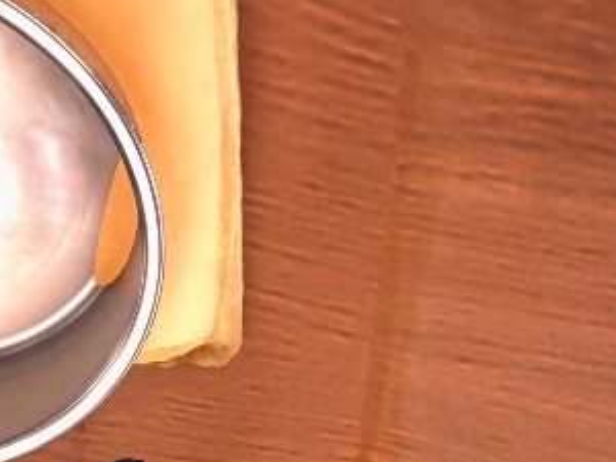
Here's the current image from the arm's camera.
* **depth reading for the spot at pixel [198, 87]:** 18.5 cm.
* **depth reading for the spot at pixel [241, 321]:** 21.2 cm.
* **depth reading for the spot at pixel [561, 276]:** 21.5 cm.
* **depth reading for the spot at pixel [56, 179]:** 19.1 cm.
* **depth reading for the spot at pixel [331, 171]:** 20.1 cm.
